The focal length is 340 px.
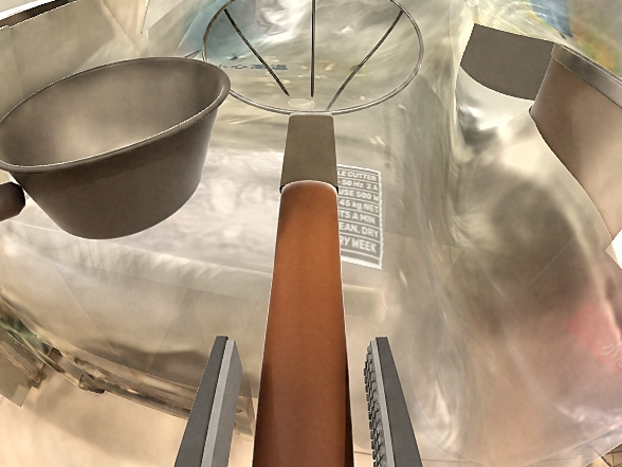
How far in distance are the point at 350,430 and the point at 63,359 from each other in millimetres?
948

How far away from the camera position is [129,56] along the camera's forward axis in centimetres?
27.0

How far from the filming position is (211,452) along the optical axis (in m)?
0.08

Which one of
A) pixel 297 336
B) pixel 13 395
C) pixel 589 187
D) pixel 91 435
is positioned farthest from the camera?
pixel 91 435

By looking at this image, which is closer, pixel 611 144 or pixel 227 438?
pixel 227 438

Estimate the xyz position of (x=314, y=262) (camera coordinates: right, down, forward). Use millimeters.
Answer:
(2, 14, 166)

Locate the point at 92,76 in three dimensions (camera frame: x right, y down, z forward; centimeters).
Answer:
(-16.9, -12.2, 20.8)

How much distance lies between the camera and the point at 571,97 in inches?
11.36

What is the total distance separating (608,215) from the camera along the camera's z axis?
0.25 metres

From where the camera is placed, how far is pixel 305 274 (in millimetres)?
160

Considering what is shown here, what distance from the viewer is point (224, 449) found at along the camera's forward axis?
95 mm

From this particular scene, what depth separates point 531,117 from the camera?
403mm

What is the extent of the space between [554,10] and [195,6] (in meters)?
0.56

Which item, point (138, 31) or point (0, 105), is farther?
point (138, 31)

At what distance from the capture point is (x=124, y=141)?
24.6 cm

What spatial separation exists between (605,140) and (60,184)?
0.43 meters

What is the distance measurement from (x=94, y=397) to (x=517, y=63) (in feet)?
4.54
